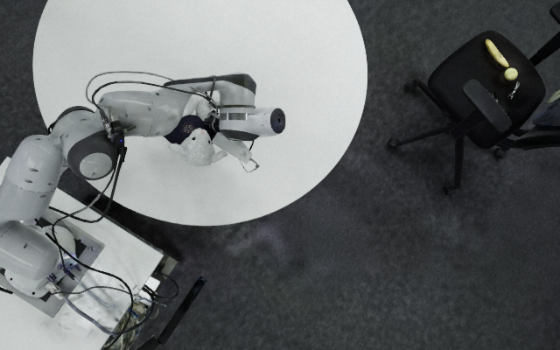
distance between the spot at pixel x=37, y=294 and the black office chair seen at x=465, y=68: 1.89 m
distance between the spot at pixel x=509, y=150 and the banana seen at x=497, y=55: 0.75 m
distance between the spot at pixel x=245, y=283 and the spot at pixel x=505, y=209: 1.47 m
